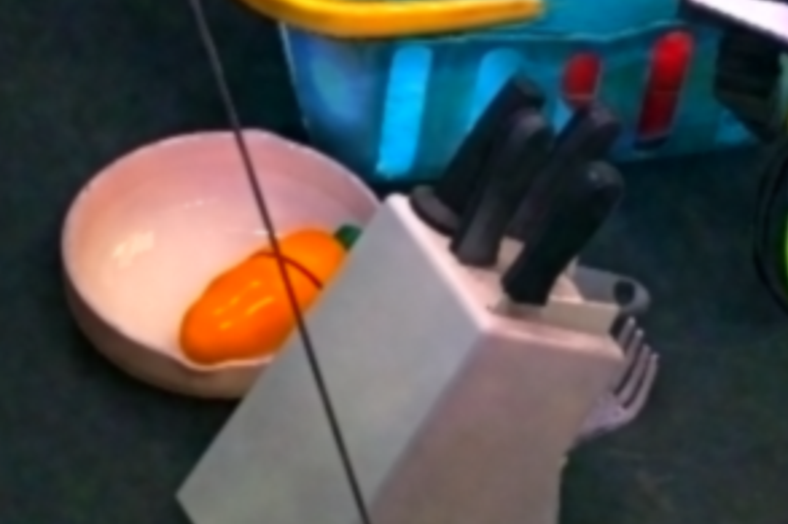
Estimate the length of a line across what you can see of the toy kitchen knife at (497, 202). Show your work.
Actual span ~ 5.6 cm
Endpoints: (473, 268), (534, 107)
Span in pixels = sqrt((534 - 473)**2 + (268 - 107)**2) = 172 px
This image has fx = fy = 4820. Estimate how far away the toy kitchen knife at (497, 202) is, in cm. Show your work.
Depth = focal length * actual span / span in pixels = 4820 * 5.6 / 172 = 156.9 cm
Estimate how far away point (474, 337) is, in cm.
152.4
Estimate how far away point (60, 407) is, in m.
1.67
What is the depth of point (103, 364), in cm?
169.1
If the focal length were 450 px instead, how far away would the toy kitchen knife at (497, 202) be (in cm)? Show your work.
Depth = focal length * actual span / span in pixels = 450 * 5.6 / 172 = 14.7 cm
